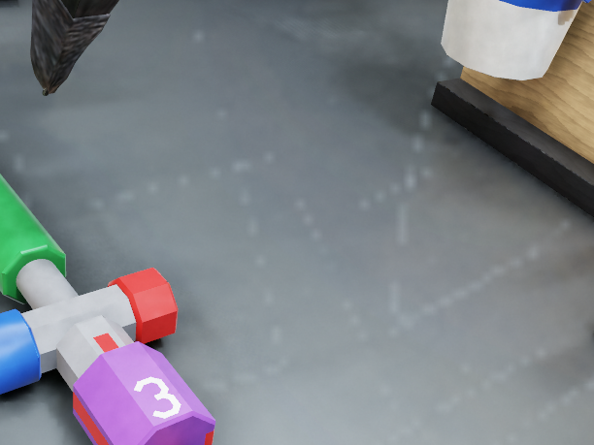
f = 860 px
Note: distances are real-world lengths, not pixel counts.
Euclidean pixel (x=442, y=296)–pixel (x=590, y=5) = 135 millimetres
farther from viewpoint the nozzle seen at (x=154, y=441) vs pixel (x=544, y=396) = pixel (x=544, y=396)
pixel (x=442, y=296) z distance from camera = 280 millimetres
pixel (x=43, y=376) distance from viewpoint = 222 millimetres
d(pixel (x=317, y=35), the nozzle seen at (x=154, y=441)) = 300 millimetres
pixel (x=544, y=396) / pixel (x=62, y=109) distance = 212 millimetres
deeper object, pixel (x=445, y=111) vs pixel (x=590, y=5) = pixel (x=445, y=111)
